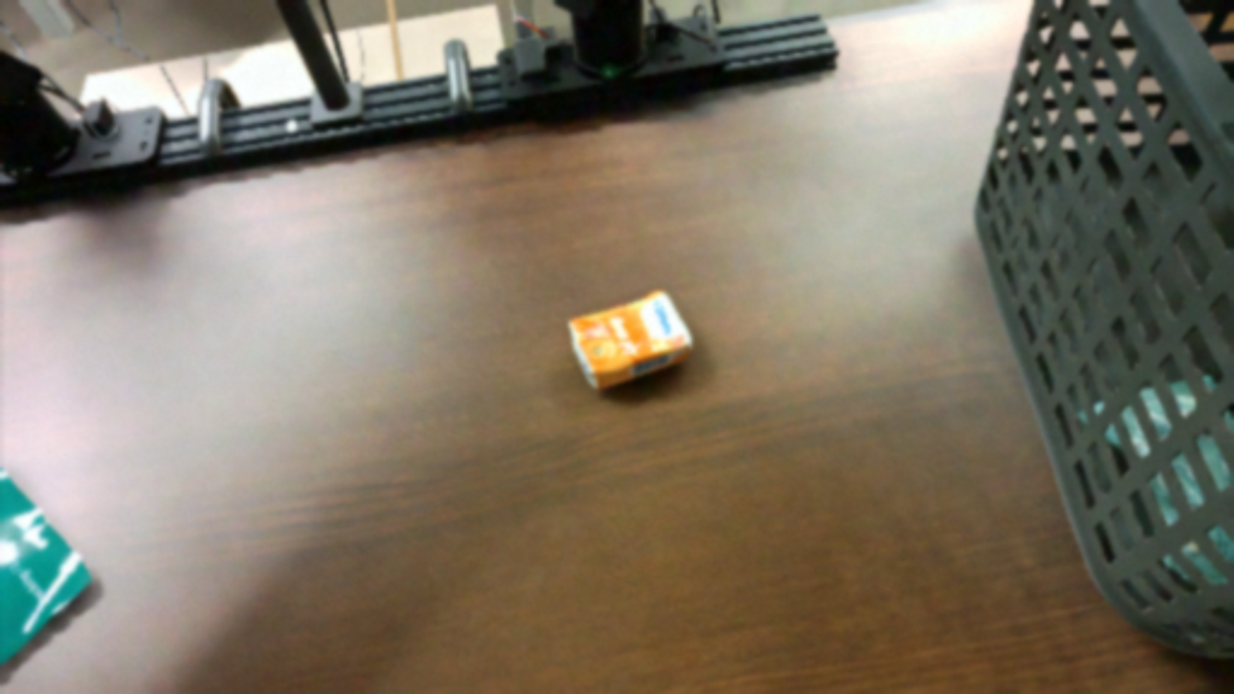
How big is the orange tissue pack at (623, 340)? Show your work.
Physical span ~ 7.6 cm
Opposite edges: (578, 356), (681, 322)
Apparent span = sqrt((681 - 578)**2 + (356 - 322)**2) = 108 px
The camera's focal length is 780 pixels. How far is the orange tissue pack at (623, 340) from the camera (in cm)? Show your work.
Distance from the camera = focal length * physical span / apparent span = 780 * 7.6 / 108 = 54.9 cm
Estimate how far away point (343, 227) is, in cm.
64.5
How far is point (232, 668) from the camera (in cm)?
46.1
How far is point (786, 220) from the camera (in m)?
0.62
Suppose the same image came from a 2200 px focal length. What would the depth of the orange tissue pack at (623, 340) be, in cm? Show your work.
Distance from the camera = focal length * physical span / apparent span = 2200 * 7.6 / 108 = 154.8 cm
